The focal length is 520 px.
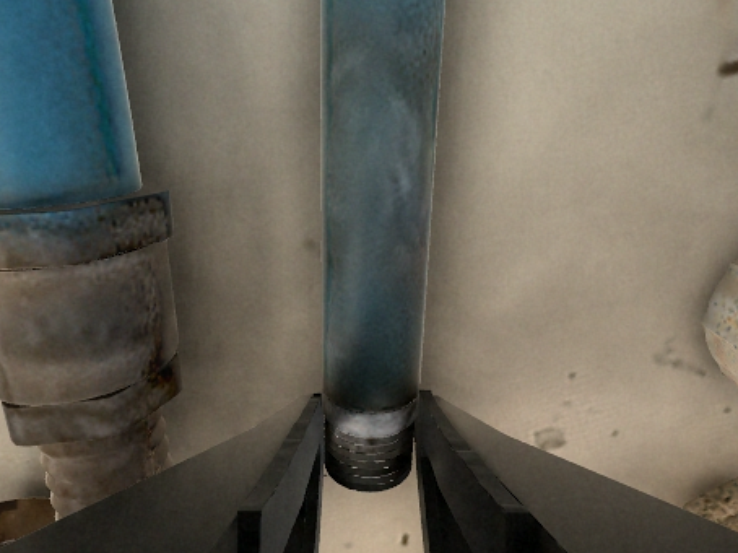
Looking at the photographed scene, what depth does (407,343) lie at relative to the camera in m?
0.101

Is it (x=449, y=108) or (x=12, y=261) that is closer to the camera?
(x=12, y=261)

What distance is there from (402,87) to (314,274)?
47mm

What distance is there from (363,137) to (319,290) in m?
0.042

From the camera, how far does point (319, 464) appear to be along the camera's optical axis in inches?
4.28

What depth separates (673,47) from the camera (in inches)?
4.05

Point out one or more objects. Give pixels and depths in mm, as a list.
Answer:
- short threaded pipe (369, 85): 83 mm

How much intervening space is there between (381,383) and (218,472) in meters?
0.042

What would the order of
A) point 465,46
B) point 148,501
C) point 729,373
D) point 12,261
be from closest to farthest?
point 148,501 → point 12,261 → point 465,46 → point 729,373

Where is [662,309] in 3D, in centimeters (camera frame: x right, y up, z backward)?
(6.7, -0.8, -12.2)

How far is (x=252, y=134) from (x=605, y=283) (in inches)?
3.30

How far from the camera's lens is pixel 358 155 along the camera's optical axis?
8.8cm

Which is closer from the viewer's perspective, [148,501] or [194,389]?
[148,501]

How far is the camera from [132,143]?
90mm

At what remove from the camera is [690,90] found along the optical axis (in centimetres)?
10.6

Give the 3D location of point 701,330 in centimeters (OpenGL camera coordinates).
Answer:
(7.7, -1.3, -12.4)

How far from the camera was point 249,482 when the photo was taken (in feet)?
0.204

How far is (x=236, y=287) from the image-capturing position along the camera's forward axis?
0.383ft
